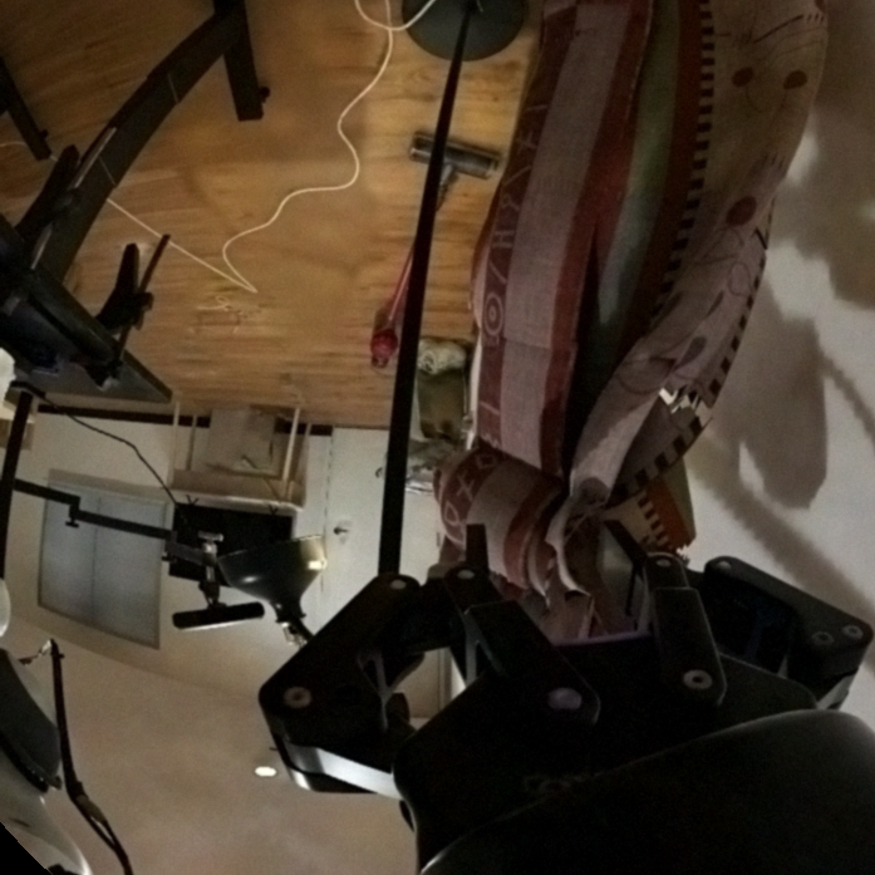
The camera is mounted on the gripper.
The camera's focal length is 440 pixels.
Relative to the gripper, pixel [657, 175] is on the right.
Seen from the wrist camera, pixel [586, 285] is offset from the fingertips by 2 cm right.
Pixel [647, 137] lies ahead of the gripper tips, along the gripper axis, by 1 cm.
The lateral offset of pixel [647, 137] from the gripper fingertips is 5 cm right.
